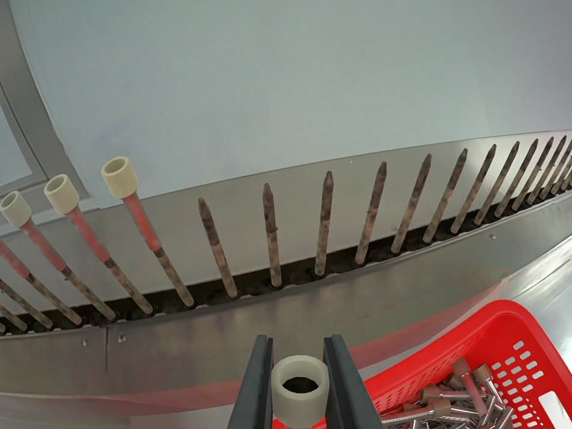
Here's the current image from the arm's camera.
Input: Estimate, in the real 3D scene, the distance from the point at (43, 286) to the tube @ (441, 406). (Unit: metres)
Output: Around 0.450 m.
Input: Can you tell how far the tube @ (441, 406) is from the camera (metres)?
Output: Around 0.251 m.
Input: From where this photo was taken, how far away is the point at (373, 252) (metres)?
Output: Around 0.356 m.
